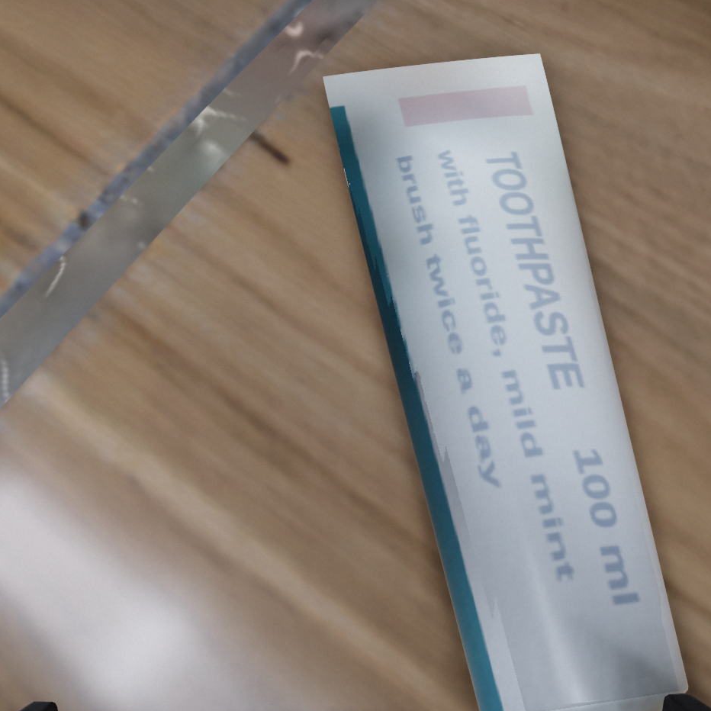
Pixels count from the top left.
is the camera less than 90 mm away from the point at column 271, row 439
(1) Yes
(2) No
2
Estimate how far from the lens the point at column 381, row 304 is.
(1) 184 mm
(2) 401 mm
1
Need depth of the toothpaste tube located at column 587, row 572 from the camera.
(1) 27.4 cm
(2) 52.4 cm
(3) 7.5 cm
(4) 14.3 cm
4
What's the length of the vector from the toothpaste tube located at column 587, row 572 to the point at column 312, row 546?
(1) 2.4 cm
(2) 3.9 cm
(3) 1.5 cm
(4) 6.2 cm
4
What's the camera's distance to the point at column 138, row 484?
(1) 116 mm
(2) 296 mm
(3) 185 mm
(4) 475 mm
3
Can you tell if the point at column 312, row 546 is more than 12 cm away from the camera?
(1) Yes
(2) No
1
